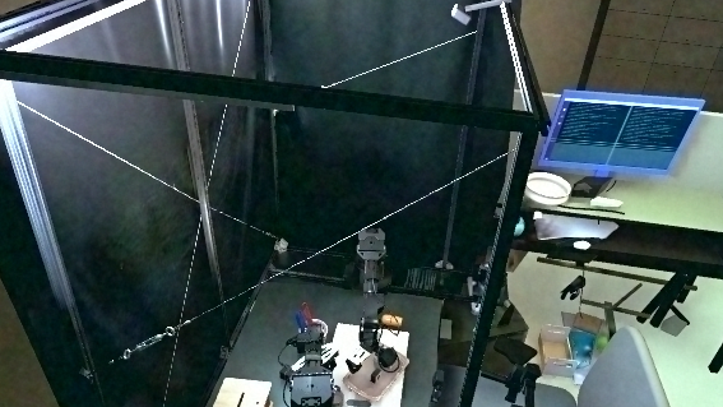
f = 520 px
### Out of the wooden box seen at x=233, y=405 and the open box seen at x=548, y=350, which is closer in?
The closer one is the wooden box.

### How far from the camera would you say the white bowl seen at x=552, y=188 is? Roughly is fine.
Looks like 8 ft.

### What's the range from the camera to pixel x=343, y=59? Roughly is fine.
It's about 6 ft away.

